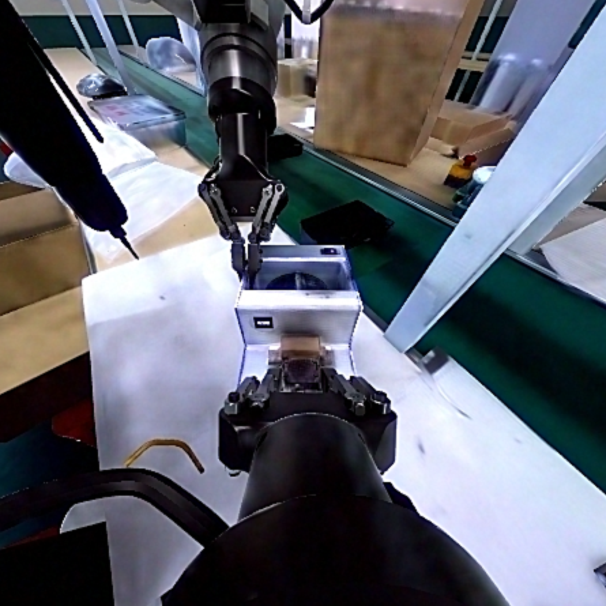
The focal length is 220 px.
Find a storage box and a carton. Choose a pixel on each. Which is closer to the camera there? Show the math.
Storage box: at (173, 139), depth ≈ 82.1 cm
Carton: at (377, 45), depth ≈ 60.4 cm
Comparison: 60.4 < 82.1
Answer: carton
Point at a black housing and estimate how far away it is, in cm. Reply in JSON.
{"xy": [313, 233], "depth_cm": 54.0}
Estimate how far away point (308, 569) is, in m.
0.029
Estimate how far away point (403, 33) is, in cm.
56.7
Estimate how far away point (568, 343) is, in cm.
37.7
